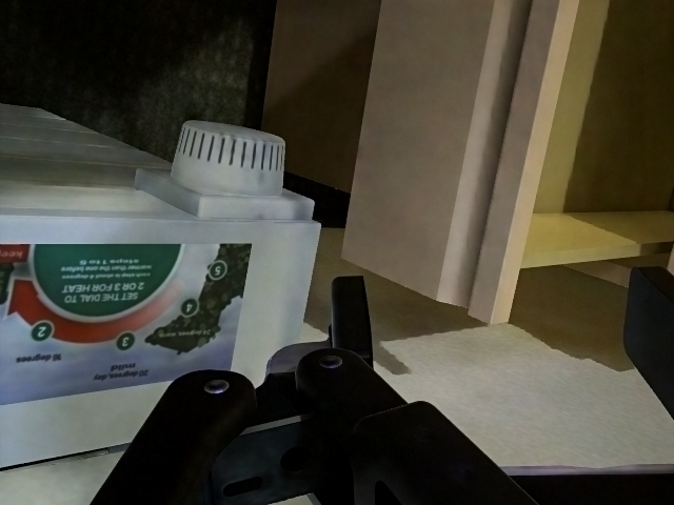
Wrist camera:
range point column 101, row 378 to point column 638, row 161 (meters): 0.650
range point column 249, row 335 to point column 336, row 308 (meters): 0.278
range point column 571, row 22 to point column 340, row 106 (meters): 0.479
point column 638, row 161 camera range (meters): 0.805
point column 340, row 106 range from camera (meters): 0.891
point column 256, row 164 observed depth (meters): 0.402
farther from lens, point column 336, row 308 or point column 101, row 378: point column 101, row 378
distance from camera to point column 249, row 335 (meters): 0.419
